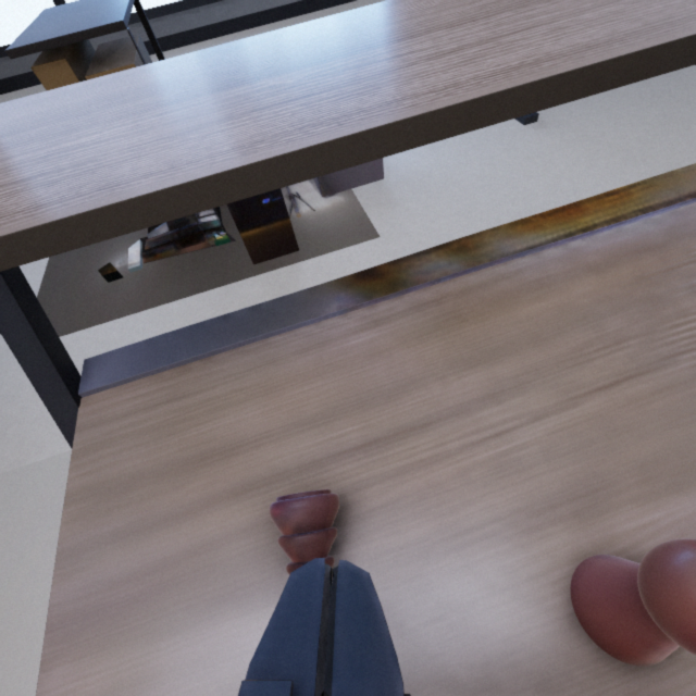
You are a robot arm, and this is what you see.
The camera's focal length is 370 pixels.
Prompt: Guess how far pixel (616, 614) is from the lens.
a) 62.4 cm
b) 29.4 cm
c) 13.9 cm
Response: c

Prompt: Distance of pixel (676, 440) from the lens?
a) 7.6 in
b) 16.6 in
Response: a

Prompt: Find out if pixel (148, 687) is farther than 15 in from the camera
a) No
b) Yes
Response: a

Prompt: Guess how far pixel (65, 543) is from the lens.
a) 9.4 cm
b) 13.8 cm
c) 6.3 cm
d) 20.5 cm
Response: d

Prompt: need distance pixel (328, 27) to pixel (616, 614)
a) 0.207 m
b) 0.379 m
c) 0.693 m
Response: b

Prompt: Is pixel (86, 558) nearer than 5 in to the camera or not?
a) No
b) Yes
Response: a

